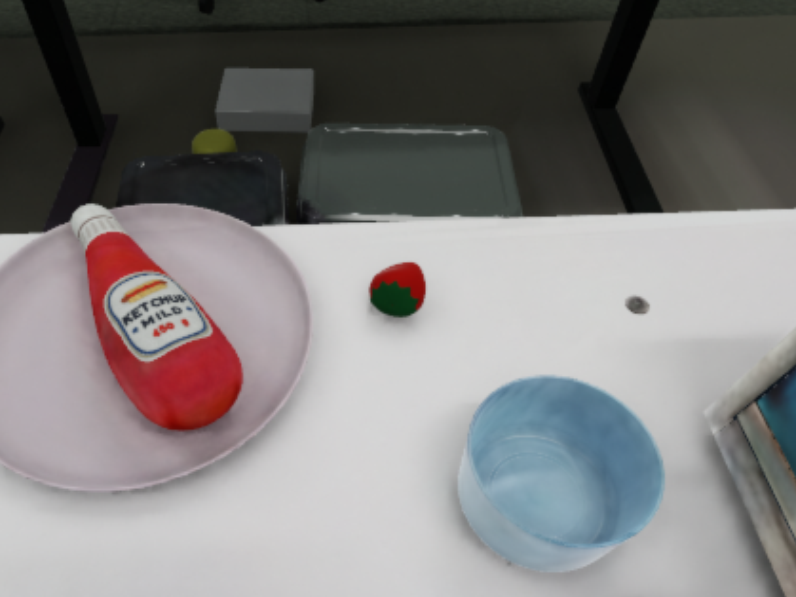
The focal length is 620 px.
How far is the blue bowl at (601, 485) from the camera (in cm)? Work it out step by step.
Physical size ≈ 12.0 cm
Edge pixels: (471, 525), (636, 415)
Apparent size = √((636 - 471)² + (525 - 415)²) = 198 px
Depth = focal length · physical size / apparent size = 620 · 12.0 / 198 = 37.6 cm
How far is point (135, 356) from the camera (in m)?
0.391
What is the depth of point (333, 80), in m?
1.735
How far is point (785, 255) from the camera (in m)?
0.536
